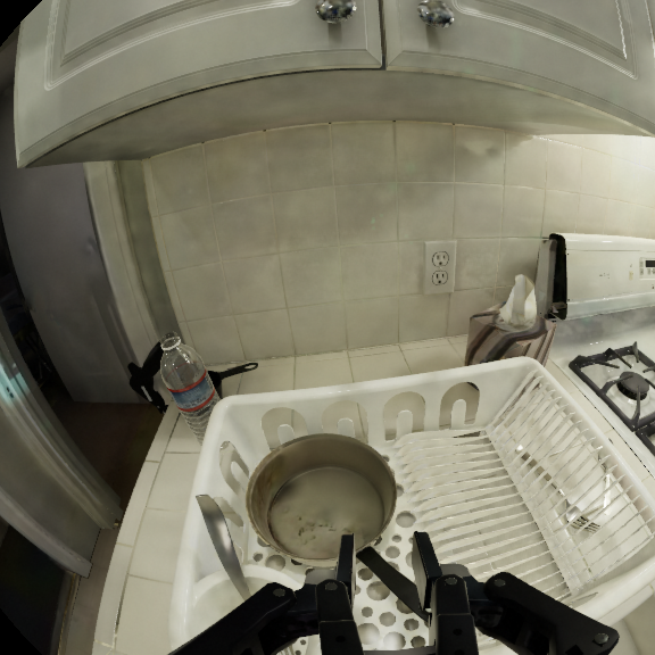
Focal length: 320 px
Would the clear water bottle at (195,407) remain out ahead of the end effector after it moves 100 millimetres forward? Yep.
Would the white dish rack at (424,473) remain out ahead of the end effector after it moves 370 millimetres forward? Nope.
Would the small metal pan at (298,497) remain out ahead of the end effector after it moves 150 millimetres forward? Yep.
Would the surface at (495,399) remain out ahead of the end effector after it moves 600 millimetres forward? Nope.
Would the surface at (167,479) remain out ahead of the end effector after it moves 180 millimetres forward? Yep.
